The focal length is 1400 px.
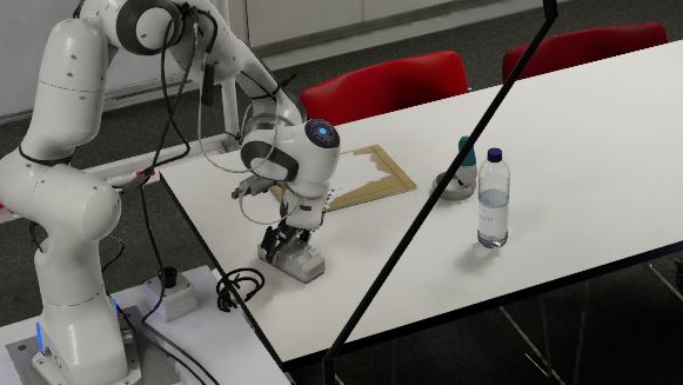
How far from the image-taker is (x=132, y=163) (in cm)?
325.6

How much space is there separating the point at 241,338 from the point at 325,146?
389mm

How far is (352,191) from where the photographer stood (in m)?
3.023

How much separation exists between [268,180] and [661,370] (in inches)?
56.41

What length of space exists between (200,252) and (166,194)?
35.1 cm

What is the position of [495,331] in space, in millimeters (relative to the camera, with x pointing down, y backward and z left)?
(375, -3770, -416)

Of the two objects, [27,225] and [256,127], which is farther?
[27,225]

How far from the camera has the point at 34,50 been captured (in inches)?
118.64

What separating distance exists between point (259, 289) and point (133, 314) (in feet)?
0.790

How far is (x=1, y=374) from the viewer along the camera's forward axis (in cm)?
252.2

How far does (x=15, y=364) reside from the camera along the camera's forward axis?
8.278 feet

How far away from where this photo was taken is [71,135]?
7.533ft

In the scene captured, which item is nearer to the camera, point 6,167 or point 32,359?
point 6,167

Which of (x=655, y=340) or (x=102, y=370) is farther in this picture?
(x=655, y=340)

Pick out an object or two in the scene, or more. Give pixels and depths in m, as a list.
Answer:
- water bottle [499, 196]: 2.749 m

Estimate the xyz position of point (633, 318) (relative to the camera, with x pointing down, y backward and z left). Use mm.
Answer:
(342, -3794, -793)

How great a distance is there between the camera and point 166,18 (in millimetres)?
2268

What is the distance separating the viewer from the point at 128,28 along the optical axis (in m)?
2.249
